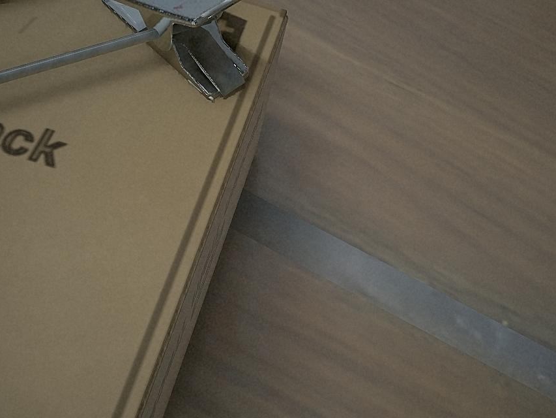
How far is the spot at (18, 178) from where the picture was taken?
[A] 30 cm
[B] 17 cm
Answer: B
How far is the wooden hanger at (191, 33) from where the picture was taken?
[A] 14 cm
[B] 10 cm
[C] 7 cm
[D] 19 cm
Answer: D
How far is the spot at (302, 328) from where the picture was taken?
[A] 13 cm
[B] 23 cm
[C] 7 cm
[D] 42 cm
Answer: B
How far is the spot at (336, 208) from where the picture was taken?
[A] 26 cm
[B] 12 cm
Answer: A
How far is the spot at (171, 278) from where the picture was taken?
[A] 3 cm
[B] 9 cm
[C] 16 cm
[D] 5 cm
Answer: C
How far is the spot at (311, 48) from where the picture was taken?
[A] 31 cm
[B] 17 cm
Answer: A
